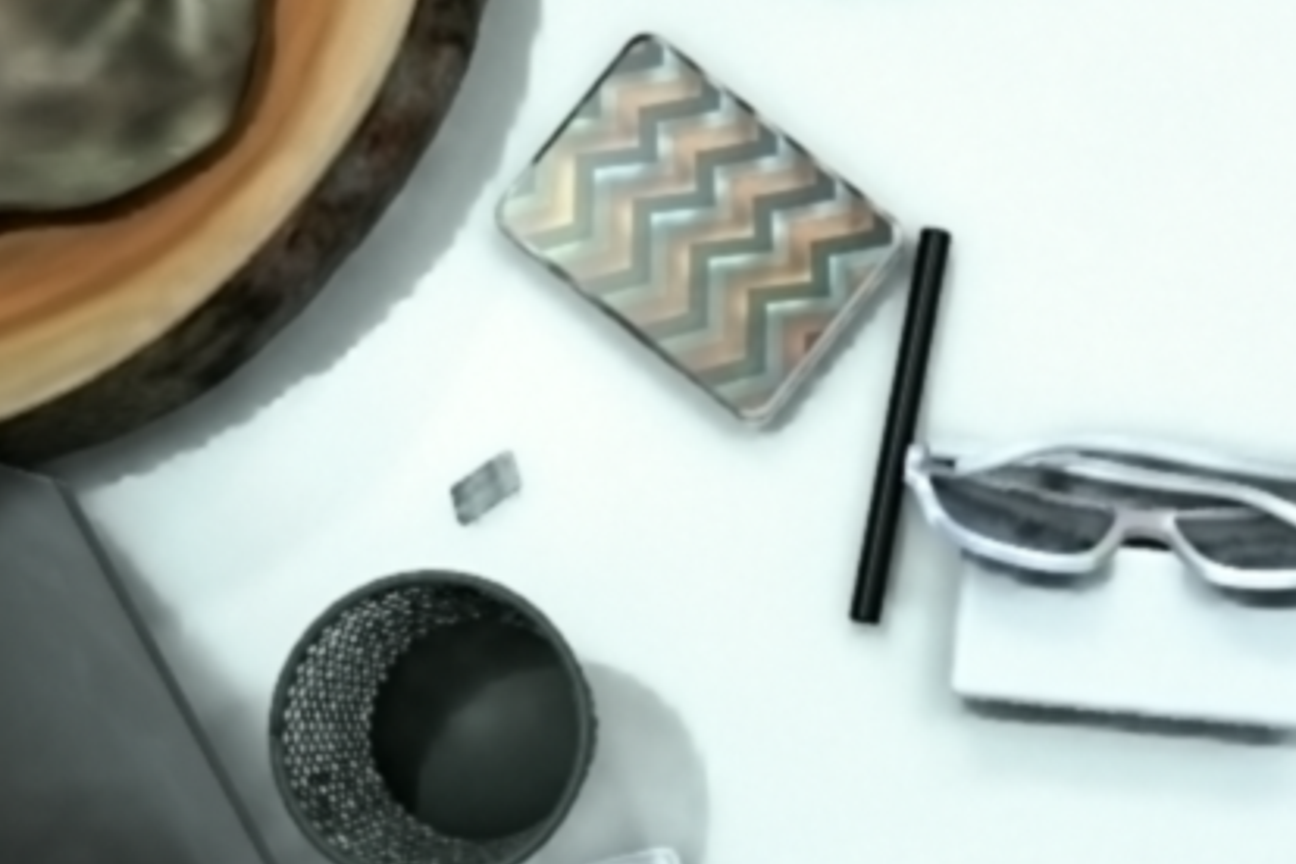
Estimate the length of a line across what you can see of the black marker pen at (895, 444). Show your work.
Actual size ≈ 12.4 cm
Opposite edges: (863, 622), (936, 228)
Apparent size = sqrt((936 - 863)^2 + (622 - 228)^2) = 401 px
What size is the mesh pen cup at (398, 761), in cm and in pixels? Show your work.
Actual size ≈ 8.7 cm
Opposite edges: (313, 847), (544, 617)
Apparent size = sqrt((544 - 313)^2 + (847 - 617)^2) = 326 px
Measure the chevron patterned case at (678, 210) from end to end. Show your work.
Actual size ≈ 10.7 cm
Opposite edges: (563, 120), (836, 334)
Apparent size = sqrt((836 - 563)^2 + (334 - 120)^2) = 347 px
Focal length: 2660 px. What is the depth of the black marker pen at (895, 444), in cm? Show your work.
Distance from the camera = focal length * actual size / apparent size = 2660 * 12.4 / 401 = 82.3 cm
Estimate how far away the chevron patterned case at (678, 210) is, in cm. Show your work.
Distance from the camera = focal length * actual size / apparent size = 2660 * 10.7 / 347 = 82.0 cm
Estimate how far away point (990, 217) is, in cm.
83.8
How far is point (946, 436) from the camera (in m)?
0.83
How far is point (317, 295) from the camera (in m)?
0.83
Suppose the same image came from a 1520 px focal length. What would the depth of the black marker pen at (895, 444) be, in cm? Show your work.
Distance from the camera = focal length * actual size / apparent size = 1520 * 12.4 / 401 = 47.0 cm
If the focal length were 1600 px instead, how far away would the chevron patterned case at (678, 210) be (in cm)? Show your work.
Distance from the camera = focal length * actual size / apparent size = 1600 * 10.7 / 347 = 49.3 cm
